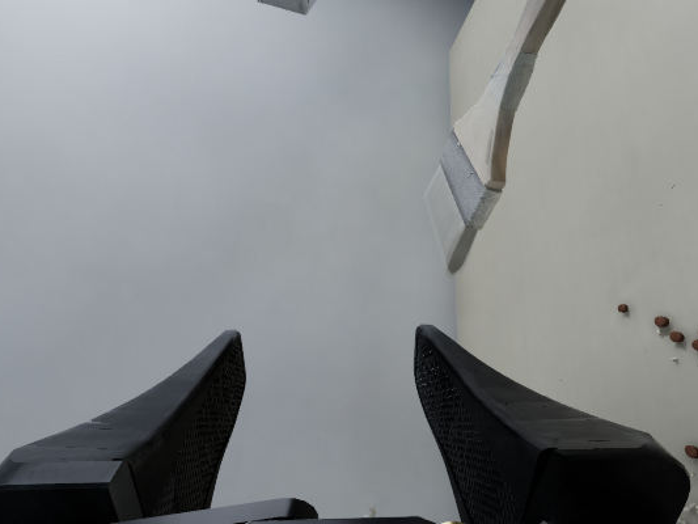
range the point at column 610, row 17 to the paint brush at column 481, row 149:
11 in.
direct distance the point at column 506, row 449–the point at column 452, row 173:
9 in.
the paint brush at column 481, row 149-the point at column 545, row 50 closer to camera:
The paint brush at column 481, row 149.
camera depth of the point at column 452, row 173:
10 in.
depth at the point at column 329, row 447:
18 in.
closer to camera (the point at column 506, row 449 vs the point at column 351, row 105):
The point at column 506, row 449.
